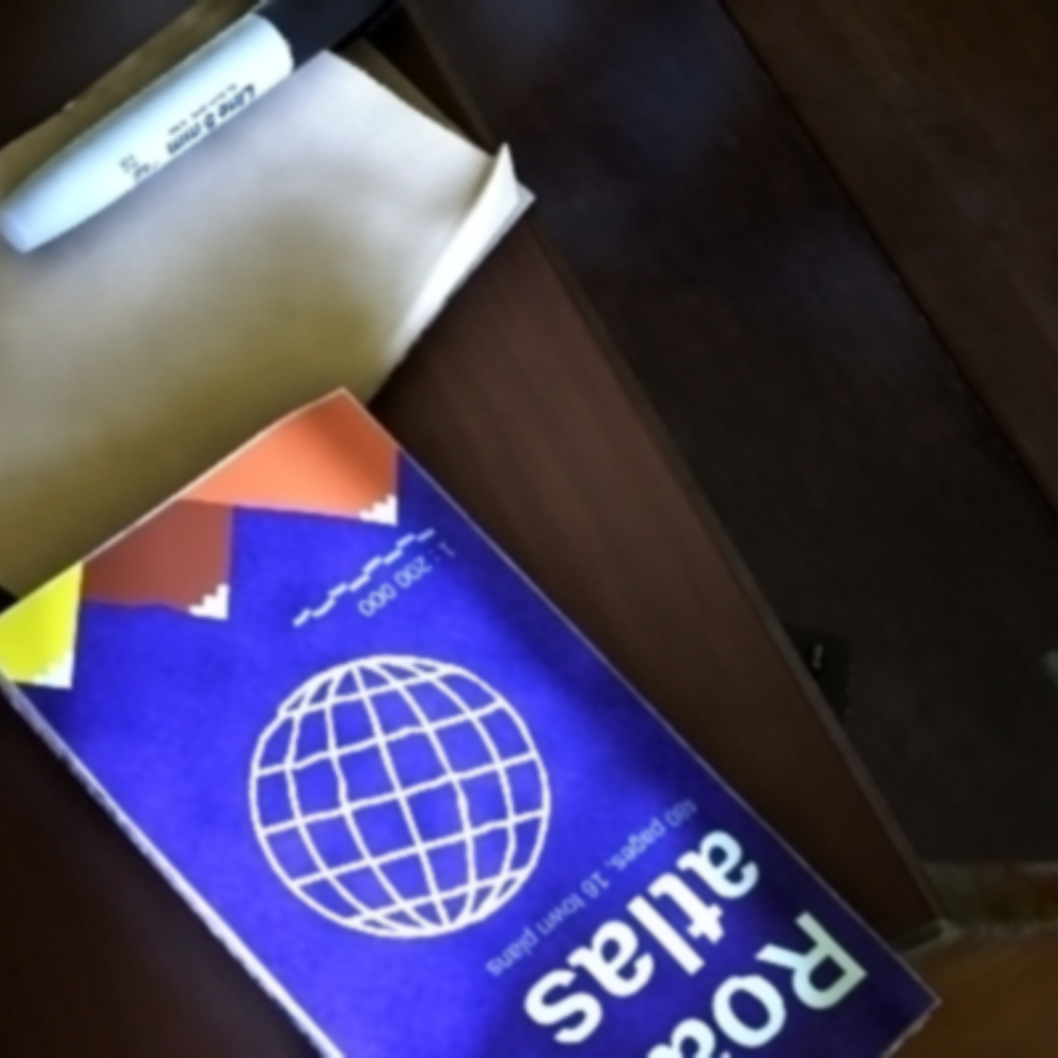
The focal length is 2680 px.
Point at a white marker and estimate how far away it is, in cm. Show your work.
Location: (83, 181)
Edge pixels: (4, 235), (280, 35)
Apparent size = √((280 - 4)² + (235 - 35)²) = 341 px
True size ≈ 8.7 cm
Depth = focal length × true size / apparent size = 2680 × 8.7 / 341 = 68.4 cm
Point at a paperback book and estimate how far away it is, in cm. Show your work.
Location: (477, 744)
Edge pixels: (272, 999), (613, 667)
Apparent size = √((613 - 272)² + (999 - 667)²) = 476 px
True size ≈ 10.5 cm
Depth = focal length × true size / apparent size = 2680 × 10.5 / 476 = 59.1 cm
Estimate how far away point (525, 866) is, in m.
0.56
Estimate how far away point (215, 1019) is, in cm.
56.1
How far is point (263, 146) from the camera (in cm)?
66.6
